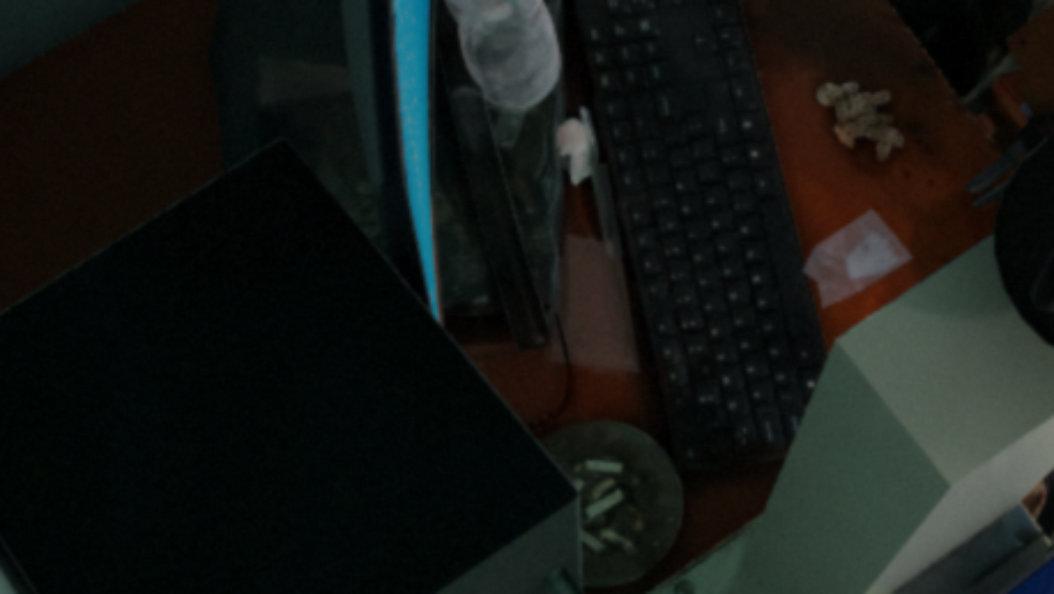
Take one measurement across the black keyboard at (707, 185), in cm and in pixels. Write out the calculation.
Physical size: about 12.8 cm
Edges: (617, 206), (782, 168)
Size in pixels = sqrt((782 - 617)^2 + (206 - 168)^2) = 169 px
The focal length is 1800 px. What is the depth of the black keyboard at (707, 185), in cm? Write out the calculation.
Depth = focal length * physical size / size in pixels = 1800 * 12.8 / 169 = 136.3 cm
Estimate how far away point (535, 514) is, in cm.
87.1
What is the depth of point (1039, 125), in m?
1.214
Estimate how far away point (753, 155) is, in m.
1.345
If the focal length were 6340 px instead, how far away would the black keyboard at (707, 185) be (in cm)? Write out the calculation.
Depth = focal length * physical size / size in pixels = 6340 * 12.8 / 169 = 480.2 cm
